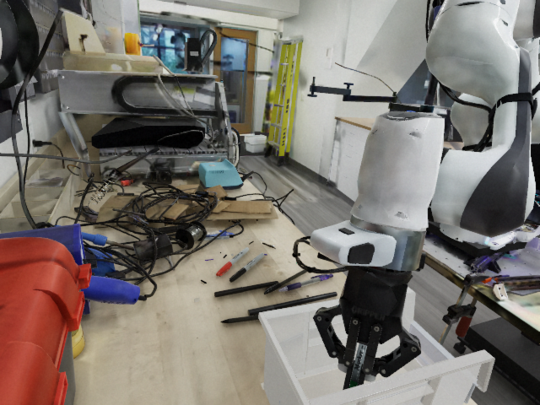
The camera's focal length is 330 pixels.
Work out how far the blue tool handle near column 118, row 289 is from the light blue soldering station near column 225, row 178. [meters] Number only.
Answer:
0.713
What is the depth value of the black power adapter near column 144, row 245 in meters? Number only.
Answer:
0.733
Can you measure the black power adapter near column 144, row 245 to the spot at column 134, row 121 in meters? Number only.
Answer:
0.744
Any idea how far the spot at column 3, row 39 is from the spot at column 321, row 326 in meters? Number only.
Answer:
0.523
Compute the depth of the blue tool handle near column 118, row 289 in camera coordinates. [meters] Number only.
Answer:
0.520
i need the depth for the light blue soldering station near column 225, row 178
[meters] Number only.
Answer:
1.191
How far does the spot at column 143, row 131 sit from the spot at column 530, row 390 in meters? Number only.
Answer:
2.026
